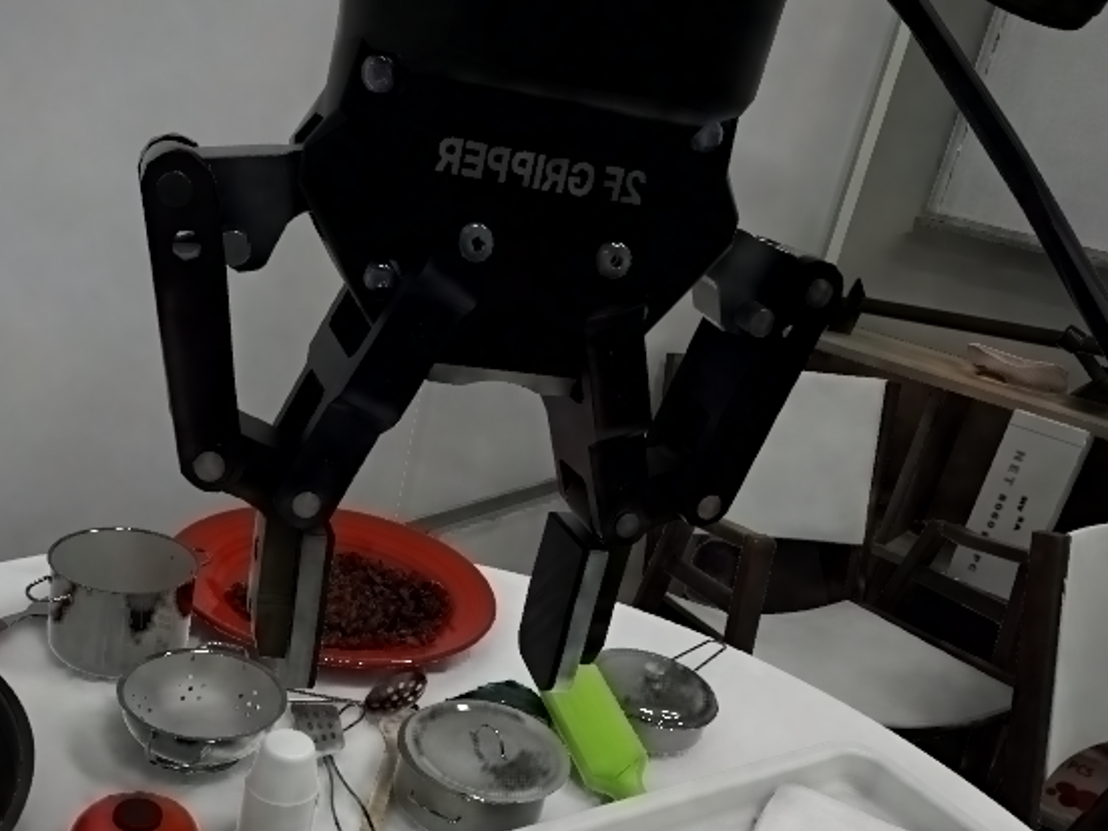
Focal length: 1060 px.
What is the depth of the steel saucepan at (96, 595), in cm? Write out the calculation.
Physical span: about 9.6 cm
Edges: (40, 578), (190, 623)
Span in pixels = sqrt((190 - 40)^2 + (623 - 578)^2) = 157 px
Distance = focal length * physical span / span in pixels = 1060 * 9.6 / 157 = 64.8 cm
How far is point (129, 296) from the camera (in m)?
0.94
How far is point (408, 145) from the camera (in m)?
0.18
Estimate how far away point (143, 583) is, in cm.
74.7
